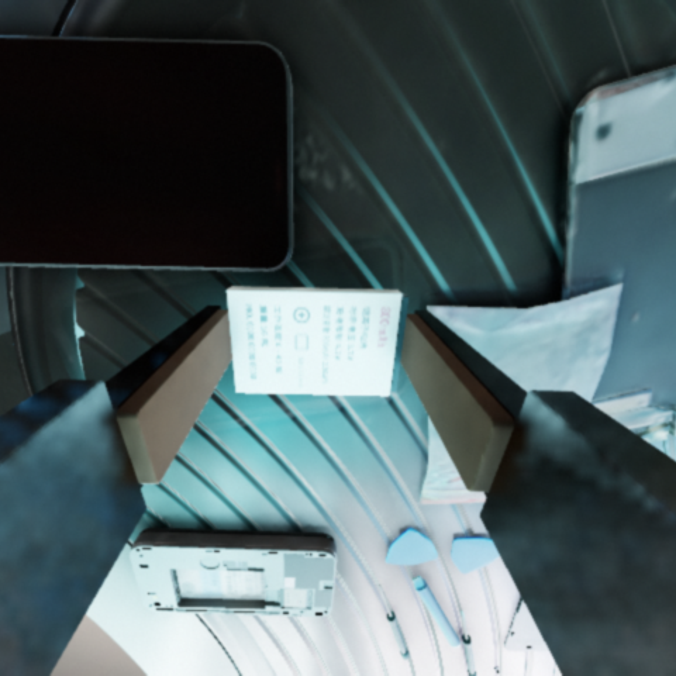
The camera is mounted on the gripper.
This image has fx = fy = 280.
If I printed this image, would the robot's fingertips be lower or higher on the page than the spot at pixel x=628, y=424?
higher
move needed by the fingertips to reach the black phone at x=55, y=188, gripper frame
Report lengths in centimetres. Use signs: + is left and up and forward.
(8.7, 4.1, 2.7)
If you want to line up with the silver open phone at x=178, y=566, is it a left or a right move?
left
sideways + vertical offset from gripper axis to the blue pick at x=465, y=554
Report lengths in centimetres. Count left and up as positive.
(-8.5, -14.6)
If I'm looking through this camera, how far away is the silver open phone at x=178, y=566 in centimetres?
15.6
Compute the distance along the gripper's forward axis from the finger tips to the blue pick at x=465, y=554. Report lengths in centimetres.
2.0
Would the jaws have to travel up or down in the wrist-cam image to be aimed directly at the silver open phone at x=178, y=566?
down
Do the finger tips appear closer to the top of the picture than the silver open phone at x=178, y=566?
yes
